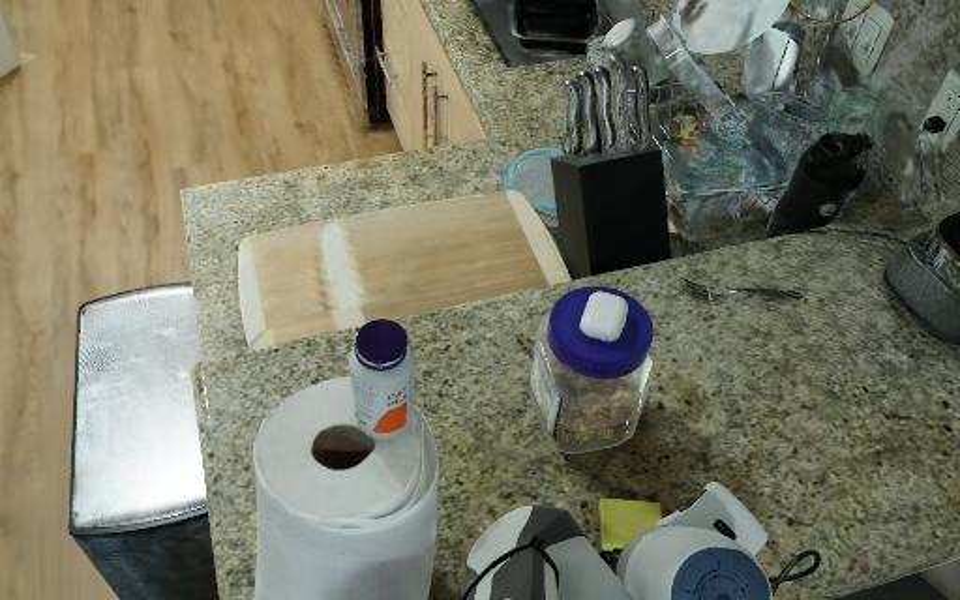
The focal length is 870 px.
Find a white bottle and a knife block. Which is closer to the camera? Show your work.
White bottle: pixel (392, 409), depth ≈ 66.6 cm
Knife block: pixel (608, 192), depth ≈ 123.8 cm
Compare the depths: 66.6 < 123.8
Closer: white bottle
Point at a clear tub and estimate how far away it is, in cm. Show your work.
Pixel: (604, 404)
Endpoints: (530, 375), (641, 412)
Size in the image = √((641 − 530)² + (412 − 375)²) = 117 px
True size ≈ 13.4 cm
Depth = focal length × true size / size in the image = 870 × 13.4 / 117 = 99.6 cm
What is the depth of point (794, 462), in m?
1.026
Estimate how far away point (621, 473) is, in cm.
100.7
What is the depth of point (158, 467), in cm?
133.6
